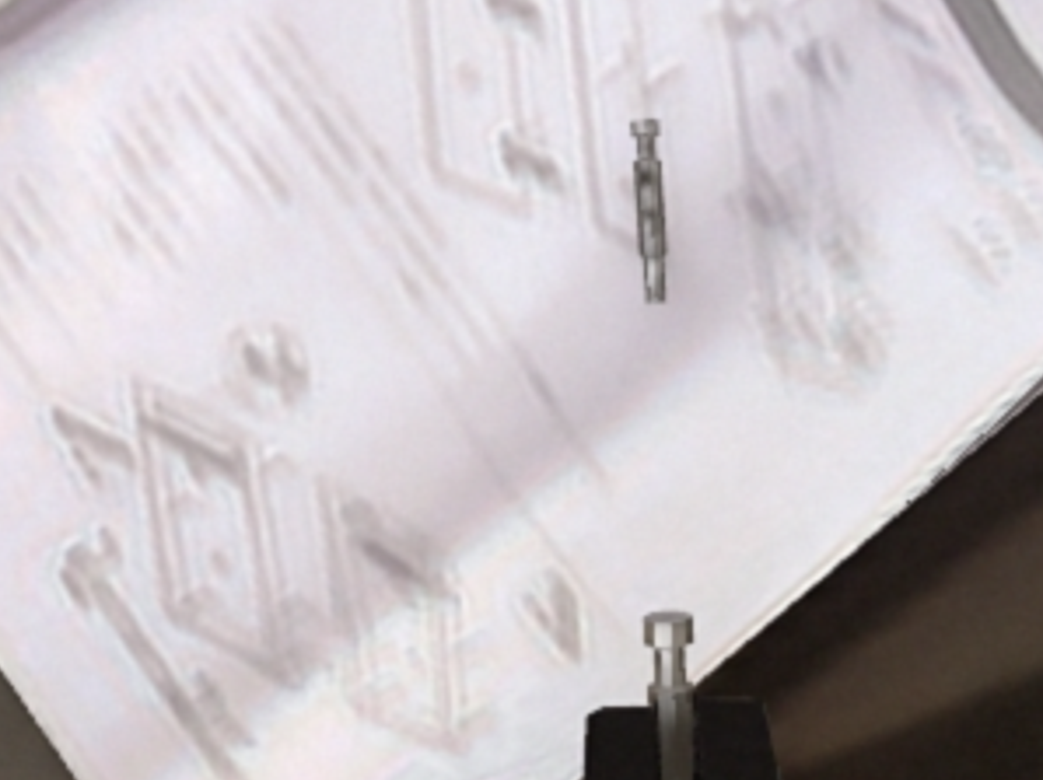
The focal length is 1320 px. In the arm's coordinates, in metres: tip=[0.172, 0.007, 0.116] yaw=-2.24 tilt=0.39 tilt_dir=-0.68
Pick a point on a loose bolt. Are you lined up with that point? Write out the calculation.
Loose bolt: at (652, 187)
Going straight down, the gripper lands at: (651, 550)
Gap right in the image ≈ 0.002 m
Gap up in the image ≈ 0.074 m
Image right, in the arm's axes = (cos(yaw), sin(yaw)) = (cos(-2.24), sin(-2.24)) = (-0.620, -0.784)
Image up, in the arm's axes = (-sin(yaw), cos(yaw)) = (0.784, -0.620)
Move = gap right × image right + gap up × image up = 0.002 × (-0.620, -0.784) + 0.074 × (0.784, -0.620) = (0.057, -0.047) m
Goal = tip + move = (0.172, 0.007) + (0.057, -0.047) = (0.229, -0.040) m
Distance to move = √(0.057² + (-0.047)²) = 0.074 m
Lined up (within 0.02 m)? 0.074 ≥ 0.02, so no
